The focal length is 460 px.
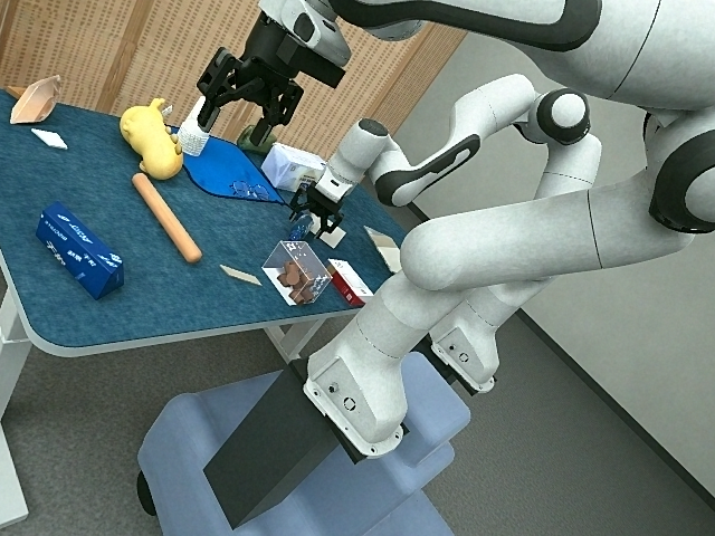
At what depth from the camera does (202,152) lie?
1.267 m

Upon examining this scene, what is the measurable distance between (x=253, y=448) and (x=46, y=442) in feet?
2.218

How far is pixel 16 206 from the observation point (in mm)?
709

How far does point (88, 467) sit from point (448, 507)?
1.394 meters

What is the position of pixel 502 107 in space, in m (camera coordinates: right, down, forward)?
(0.320, -0.357, 1.047)

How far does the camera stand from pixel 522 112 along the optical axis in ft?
3.510

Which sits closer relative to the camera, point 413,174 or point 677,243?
point 677,243

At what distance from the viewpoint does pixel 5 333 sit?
3.054 ft

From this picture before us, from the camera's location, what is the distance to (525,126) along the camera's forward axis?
110.8 centimetres

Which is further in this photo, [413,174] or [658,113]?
[413,174]

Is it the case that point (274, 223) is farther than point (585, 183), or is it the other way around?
point (274, 223)

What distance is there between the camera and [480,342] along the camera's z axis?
118.2 cm

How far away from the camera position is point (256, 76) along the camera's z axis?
578 millimetres

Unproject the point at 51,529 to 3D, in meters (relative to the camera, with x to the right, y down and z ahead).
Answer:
(-0.716, 0.614, 1.041)

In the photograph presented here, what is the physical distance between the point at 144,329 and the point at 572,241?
615mm

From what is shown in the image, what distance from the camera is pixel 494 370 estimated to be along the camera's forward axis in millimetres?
1201

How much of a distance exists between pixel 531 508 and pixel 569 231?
214.5 centimetres
